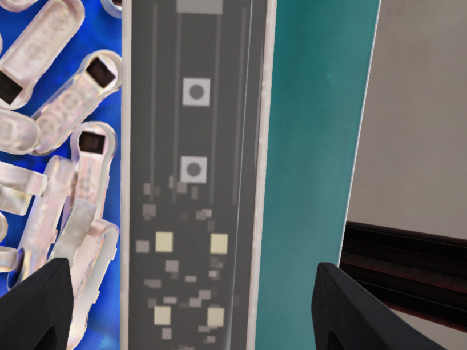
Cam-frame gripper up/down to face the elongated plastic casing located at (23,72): Up
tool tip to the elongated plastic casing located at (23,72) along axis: 106 millimeters
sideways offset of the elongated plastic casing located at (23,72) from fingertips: Left: 68 millimeters
